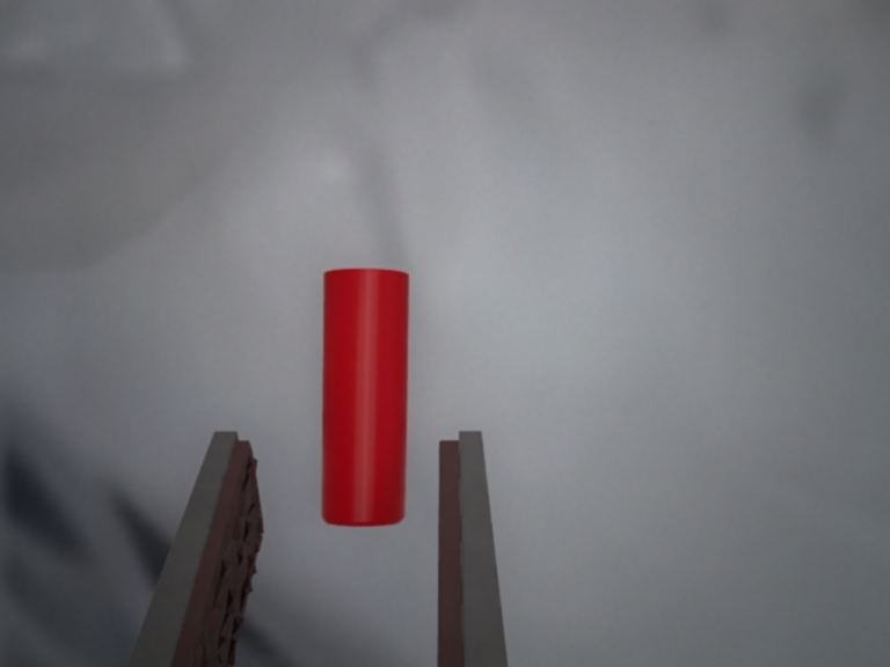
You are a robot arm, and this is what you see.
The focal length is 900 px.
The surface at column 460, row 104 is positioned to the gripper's right.
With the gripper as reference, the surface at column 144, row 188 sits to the left.
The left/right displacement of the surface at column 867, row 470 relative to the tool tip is 0.09 meters to the right.
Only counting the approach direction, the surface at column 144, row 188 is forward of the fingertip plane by 0.05 meters.
